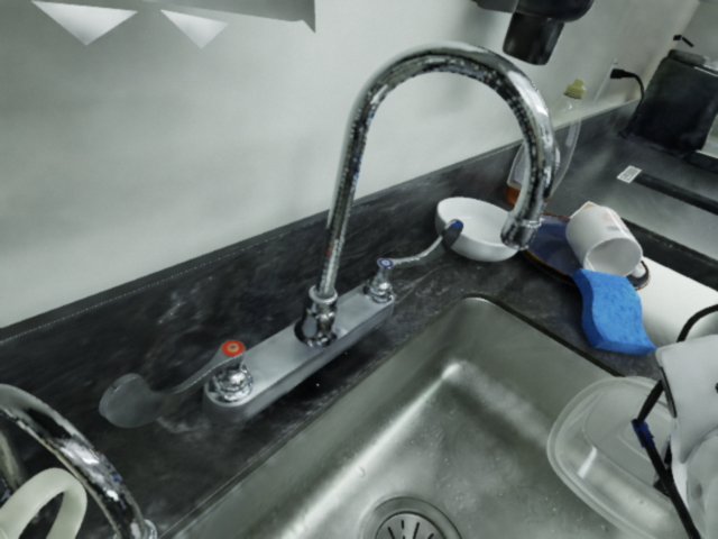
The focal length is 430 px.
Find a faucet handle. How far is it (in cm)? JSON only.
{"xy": [451, 237], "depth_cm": 50.1}
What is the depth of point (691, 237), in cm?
89.6
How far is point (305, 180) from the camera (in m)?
0.412
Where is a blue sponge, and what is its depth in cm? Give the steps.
Location: (615, 312)
Edge pixels: (598, 271), (623, 352)
Span in the image = sqrt((623 - 598)^2 + (352 - 271)^2) = 85 px
Actual span ≈ 11.4 cm
Distance from the camera = focal length * actual span / span in the image = 430 * 11.4 / 85 = 57.7 cm
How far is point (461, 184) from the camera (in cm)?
70.2
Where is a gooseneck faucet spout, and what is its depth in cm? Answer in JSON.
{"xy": [525, 103], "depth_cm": 24.3}
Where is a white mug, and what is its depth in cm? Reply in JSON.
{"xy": [585, 234], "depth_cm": 65.3}
